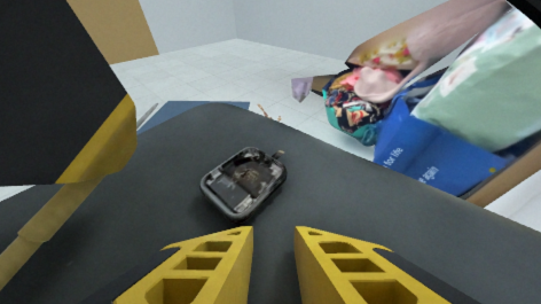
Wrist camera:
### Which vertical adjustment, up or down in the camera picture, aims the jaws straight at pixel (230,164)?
Up.

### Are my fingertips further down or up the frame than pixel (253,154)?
Down.

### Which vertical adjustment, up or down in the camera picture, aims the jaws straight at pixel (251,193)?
Up.

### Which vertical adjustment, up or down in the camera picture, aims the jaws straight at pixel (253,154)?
Up.

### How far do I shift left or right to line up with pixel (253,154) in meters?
0.013 m to the left.

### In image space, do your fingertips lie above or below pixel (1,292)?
Above.

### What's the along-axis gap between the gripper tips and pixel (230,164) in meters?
0.039 m.

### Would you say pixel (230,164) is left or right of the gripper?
Left.

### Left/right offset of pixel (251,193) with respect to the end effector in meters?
0.012 m to the left.

